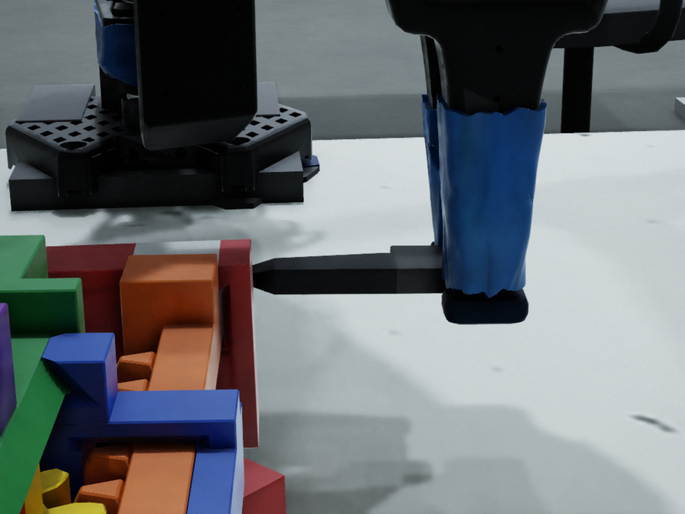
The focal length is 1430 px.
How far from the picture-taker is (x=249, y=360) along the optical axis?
0.983ft

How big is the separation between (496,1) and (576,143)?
304 millimetres

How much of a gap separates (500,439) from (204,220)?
0.183m

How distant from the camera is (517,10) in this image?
0.272 meters

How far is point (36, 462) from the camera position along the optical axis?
201 millimetres

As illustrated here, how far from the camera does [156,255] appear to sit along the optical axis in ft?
0.952

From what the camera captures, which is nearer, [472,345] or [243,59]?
[472,345]

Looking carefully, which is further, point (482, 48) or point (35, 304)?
point (482, 48)

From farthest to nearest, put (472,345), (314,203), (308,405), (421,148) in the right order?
(421,148) > (314,203) > (472,345) > (308,405)

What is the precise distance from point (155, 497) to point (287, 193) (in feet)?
0.949

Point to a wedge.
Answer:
(311, 270)

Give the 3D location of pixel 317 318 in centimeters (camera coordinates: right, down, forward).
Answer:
(-0.7, 1.7, 39.5)

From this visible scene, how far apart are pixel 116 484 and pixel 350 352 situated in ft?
0.524

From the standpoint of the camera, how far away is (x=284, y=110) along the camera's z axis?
1.766 feet

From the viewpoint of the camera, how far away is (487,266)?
0.294 metres

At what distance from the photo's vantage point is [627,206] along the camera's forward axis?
1.609ft

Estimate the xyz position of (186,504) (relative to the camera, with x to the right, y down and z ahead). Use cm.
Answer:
(-2.3, 3.6, 21.2)

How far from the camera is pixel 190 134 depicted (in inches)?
18.45
